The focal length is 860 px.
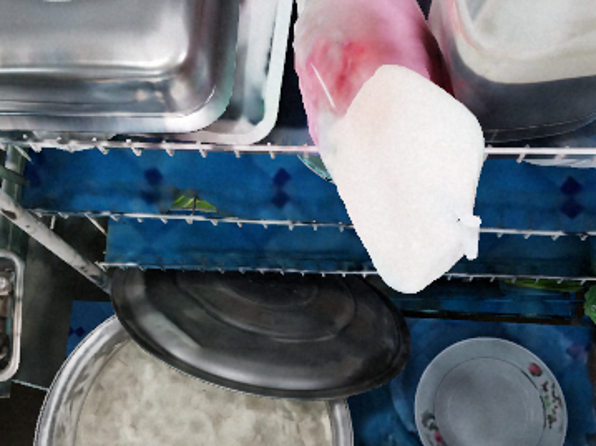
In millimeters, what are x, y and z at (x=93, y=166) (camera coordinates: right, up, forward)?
(-251, 69, 1049)

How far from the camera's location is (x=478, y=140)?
0.572 meters

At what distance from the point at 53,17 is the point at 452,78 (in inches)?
12.57

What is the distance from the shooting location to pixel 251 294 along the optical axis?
1294 millimetres

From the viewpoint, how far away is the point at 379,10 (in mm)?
645

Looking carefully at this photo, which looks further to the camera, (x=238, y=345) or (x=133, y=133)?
(x=238, y=345)

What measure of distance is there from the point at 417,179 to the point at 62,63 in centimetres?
29.8

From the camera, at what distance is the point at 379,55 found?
63.1cm

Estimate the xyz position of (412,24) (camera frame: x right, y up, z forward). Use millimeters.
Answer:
(85, 149, 646)

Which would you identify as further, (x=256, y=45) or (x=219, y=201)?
(x=219, y=201)

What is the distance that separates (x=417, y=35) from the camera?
643 mm

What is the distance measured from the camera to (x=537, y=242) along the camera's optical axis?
4.138ft

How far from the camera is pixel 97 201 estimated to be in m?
1.038

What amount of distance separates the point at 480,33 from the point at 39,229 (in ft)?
2.132

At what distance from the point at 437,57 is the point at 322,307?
0.708m

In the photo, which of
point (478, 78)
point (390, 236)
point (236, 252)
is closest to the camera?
point (390, 236)

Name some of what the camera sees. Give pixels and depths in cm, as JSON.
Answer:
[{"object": "rectangular steel tray", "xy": [150, 60], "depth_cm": 66.6}]

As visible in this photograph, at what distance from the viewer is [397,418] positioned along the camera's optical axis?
1387 mm
